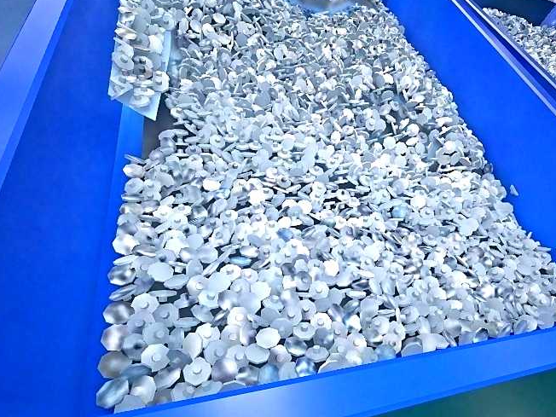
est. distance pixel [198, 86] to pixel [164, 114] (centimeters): 5
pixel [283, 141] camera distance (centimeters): 31
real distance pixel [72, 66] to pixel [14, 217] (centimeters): 12
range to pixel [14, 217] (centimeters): 14
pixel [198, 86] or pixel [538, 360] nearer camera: pixel [538, 360]
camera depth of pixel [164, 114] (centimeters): 32
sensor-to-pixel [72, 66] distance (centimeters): 21
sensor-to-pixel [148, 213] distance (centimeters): 23
